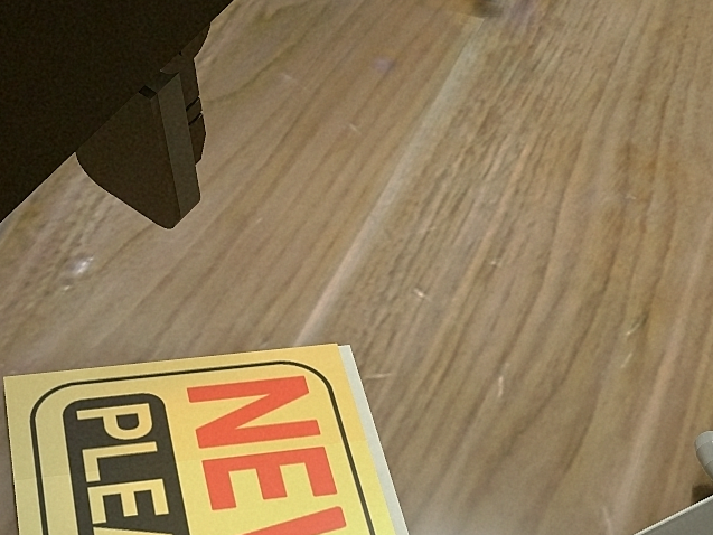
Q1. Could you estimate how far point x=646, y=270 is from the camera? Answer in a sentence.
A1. Its depth is about 58.4 centimetres.

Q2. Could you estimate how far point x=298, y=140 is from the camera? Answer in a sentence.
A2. Its depth is about 62.4 centimetres.

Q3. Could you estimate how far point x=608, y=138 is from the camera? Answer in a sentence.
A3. Its depth is about 63.8 centimetres.

